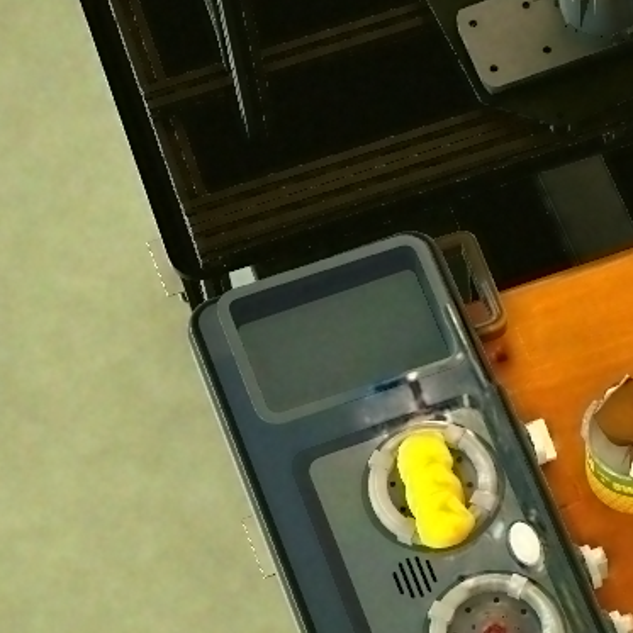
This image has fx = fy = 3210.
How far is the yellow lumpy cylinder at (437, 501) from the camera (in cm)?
214.0
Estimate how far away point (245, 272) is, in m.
2.511
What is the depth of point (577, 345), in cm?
216.3
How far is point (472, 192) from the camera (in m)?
2.284
